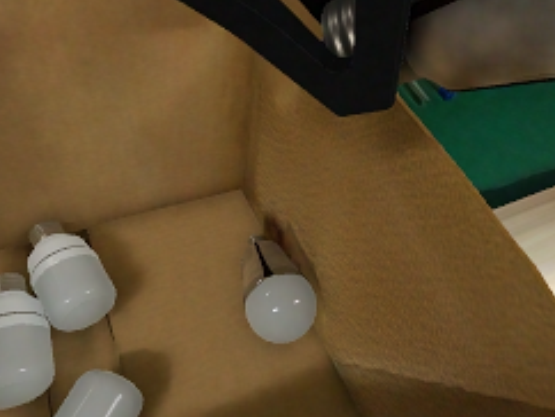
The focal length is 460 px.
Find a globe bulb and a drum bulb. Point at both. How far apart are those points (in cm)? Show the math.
Globe bulb: at (290, 299), depth ≈ 34.9 cm
Drum bulb: at (8, 363), depth ≈ 29.1 cm
Difference in the image plane ≈ 18.1 cm
Depth difference = 34.9 − 29.1 = 5.8 cm
Distance = √(difference in the image plane² + depth difference²) = √(18.1² + 5.8²) = 19.0 cm
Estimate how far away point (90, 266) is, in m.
0.348
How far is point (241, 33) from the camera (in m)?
0.093
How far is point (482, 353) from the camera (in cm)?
21.3
